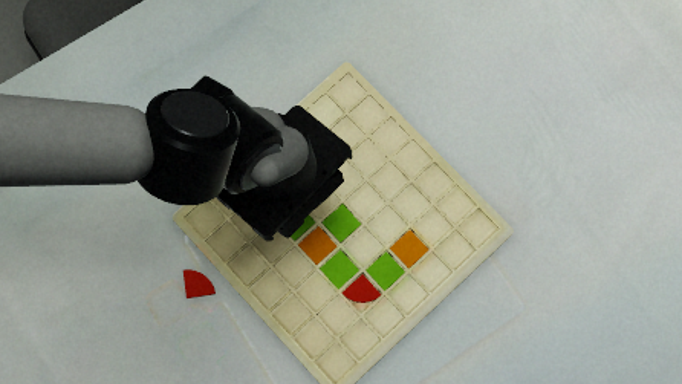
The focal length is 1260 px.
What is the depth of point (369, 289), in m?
1.128
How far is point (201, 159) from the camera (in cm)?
83.9
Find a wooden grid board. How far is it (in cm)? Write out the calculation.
Location: (405, 173)
Opposite edges: (253, 308), (432, 147)
Size in pixels = sqrt((432 - 253)^2 + (308 - 147)^2) = 241 px
True size: about 21.8 cm
Depth = focal length * true size / size in pixels = 1260 * 21.8 / 241 = 114.0 cm
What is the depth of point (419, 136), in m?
1.166
